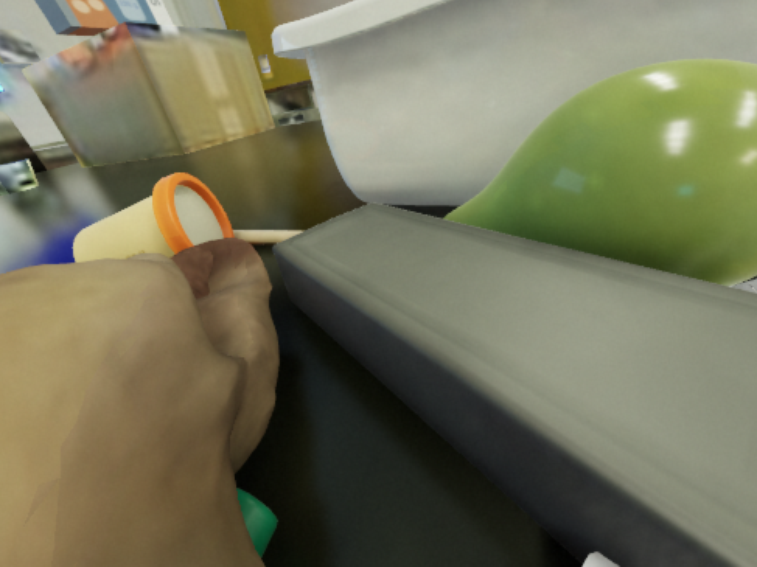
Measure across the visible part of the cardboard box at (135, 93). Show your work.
True span ≈ 64.2 cm
Edges: (51, 117), (253, 60)
Apparent span = √((253 − 51)² + (117 − 60)²) = 210 px
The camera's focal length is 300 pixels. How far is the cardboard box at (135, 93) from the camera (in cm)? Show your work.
Depth = focal length × true span / apparent span = 300 × 64.2 / 210 = 91.7 cm
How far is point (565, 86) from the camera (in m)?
0.115
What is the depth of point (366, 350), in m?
0.080
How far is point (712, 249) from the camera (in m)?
0.063
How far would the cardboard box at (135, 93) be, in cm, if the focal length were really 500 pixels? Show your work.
Depth = focal length × true span / apparent span = 500 × 64.2 / 210 = 152.9 cm
